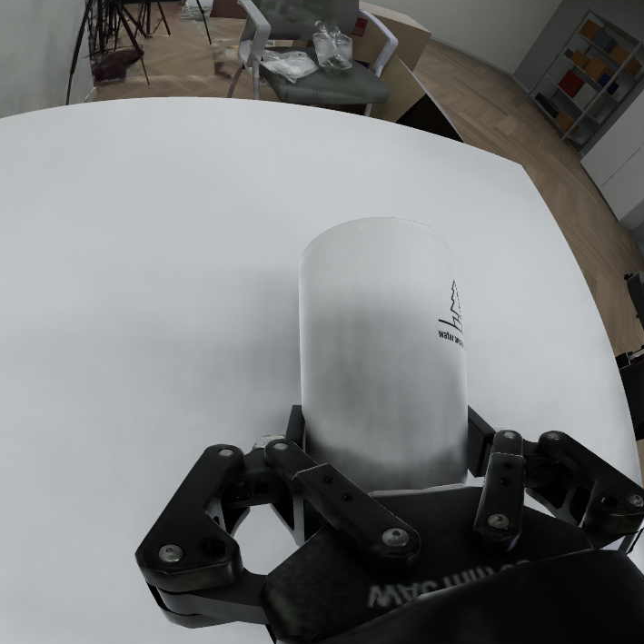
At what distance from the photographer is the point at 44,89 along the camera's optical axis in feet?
2.66

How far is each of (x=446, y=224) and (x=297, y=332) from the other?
19.4cm

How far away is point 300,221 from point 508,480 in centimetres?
23.1

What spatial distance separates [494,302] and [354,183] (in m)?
0.17

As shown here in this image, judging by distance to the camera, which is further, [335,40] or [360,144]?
[335,40]

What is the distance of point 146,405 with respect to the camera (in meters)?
0.17

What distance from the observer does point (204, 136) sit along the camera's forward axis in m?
0.28

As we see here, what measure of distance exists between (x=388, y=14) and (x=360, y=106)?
1.849 ft

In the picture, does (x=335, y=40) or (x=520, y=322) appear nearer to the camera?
(x=520, y=322)

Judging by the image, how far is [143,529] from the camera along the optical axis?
14.1 centimetres

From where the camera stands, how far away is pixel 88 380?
0.17 meters

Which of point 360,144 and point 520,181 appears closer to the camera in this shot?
point 360,144

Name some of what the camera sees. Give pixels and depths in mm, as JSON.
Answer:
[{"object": "crumpled bag", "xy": [332, 50], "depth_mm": 938}, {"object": "flat bag", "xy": [296, 63], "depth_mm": 942}]

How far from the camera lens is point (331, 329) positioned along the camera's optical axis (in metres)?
0.13

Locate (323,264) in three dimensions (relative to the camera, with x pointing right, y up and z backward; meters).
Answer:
(0.001, 0.025, -0.145)

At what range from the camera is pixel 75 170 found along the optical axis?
226 millimetres

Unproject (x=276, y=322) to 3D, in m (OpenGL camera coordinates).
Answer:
(-0.029, -0.001, -0.216)

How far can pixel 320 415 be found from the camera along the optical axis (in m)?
0.12
